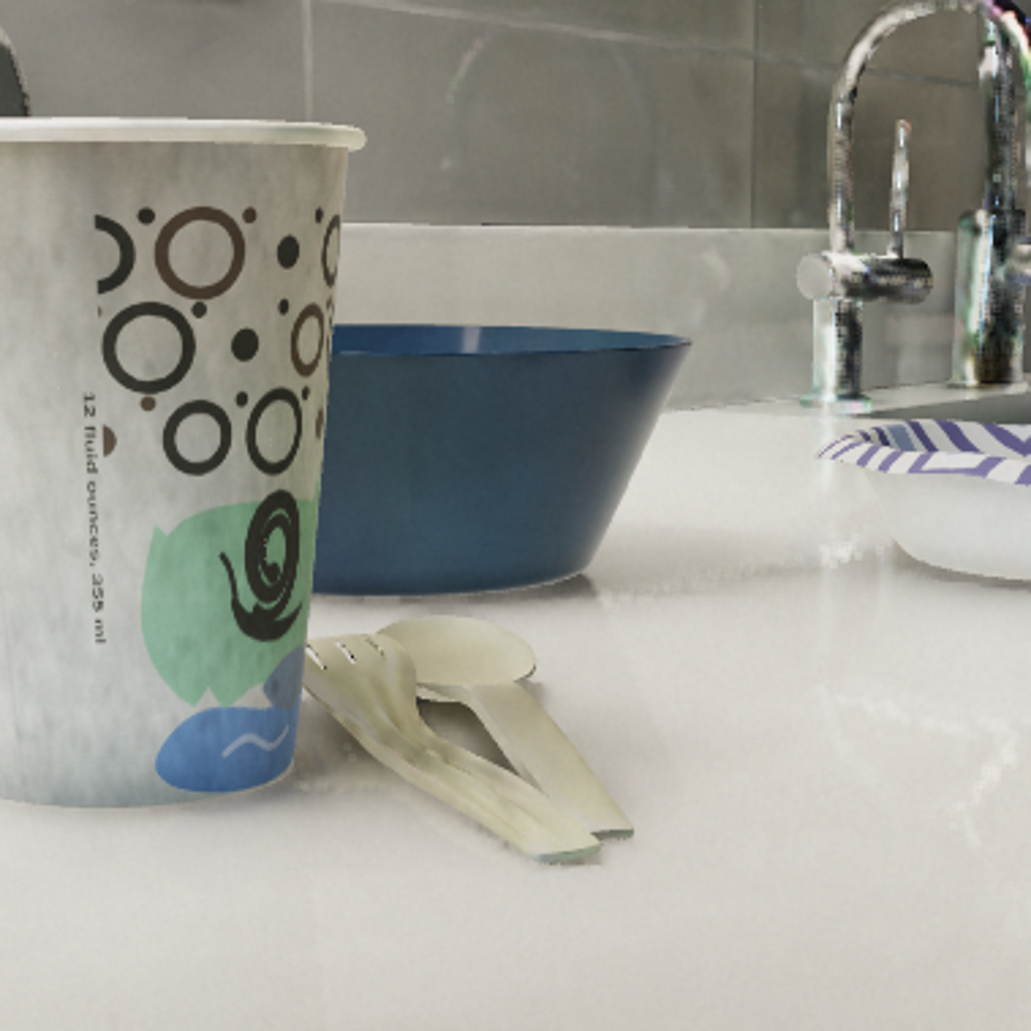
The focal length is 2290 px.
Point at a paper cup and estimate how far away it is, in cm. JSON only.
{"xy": [148, 613], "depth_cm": 38.3}
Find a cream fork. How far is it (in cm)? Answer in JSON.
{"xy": [442, 771], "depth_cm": 40.8}
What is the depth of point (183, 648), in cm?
38.7
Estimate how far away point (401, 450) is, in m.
0.590
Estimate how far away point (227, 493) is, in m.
0.384
